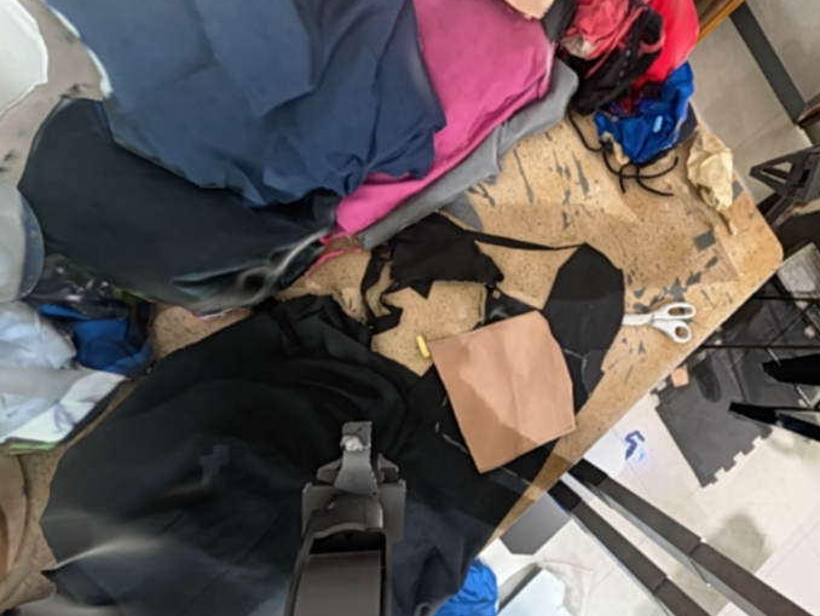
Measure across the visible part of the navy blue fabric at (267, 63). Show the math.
Physical span ≈ 37.8 cm
Opposite edges: (104, 108), (417, 22)
Apparent span = √((417 - 104)² + (108 - 22)²) = 325 px
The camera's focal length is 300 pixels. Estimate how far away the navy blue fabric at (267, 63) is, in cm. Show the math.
Distance from the camera = focal length · physical span / apparent span = 300 · 37.8 / 325 = 34.9 cm
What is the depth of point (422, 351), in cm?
53.5
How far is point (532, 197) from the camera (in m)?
0.581
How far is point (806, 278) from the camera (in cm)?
154.2
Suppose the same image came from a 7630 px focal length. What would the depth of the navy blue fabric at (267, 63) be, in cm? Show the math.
Distance from the camera = focal length · physical span / apparent span = 7630 · 37.8 / 325 = 887.4 cm
